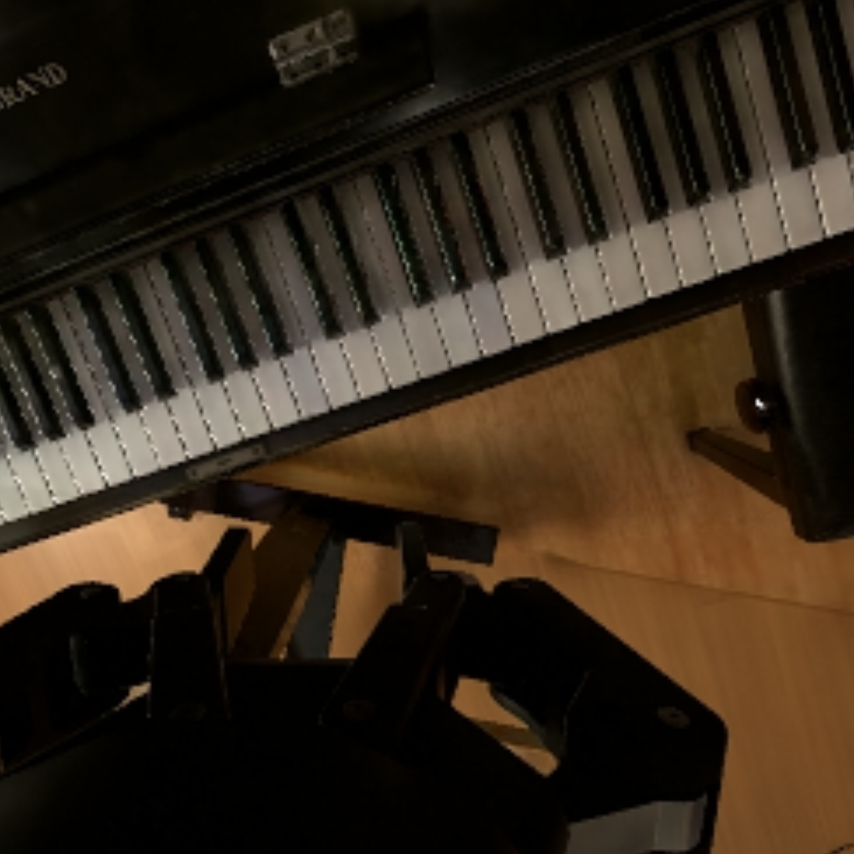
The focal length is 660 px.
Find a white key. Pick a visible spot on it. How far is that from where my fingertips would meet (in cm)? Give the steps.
Where the fingertips would meet: pixel (326, 554), depth ≈ 20.0 cm
White key: pixel (285, 404), depth ≈ 49.8 cm
Ahead = object depth - fingertip depth = 49.8 - 20.0 = 29.8 cm
Right of the fingertips ≈ -5.4 cm
Down from the fingertips ≈ -7.1 cm
Total distance = √(ahead² + right² + down²) = √(29.8² + (-5.4)² + (-7.1)²) = 31.1 cm
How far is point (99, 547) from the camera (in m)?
1.367
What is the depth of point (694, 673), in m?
1.322
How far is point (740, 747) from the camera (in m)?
1.350
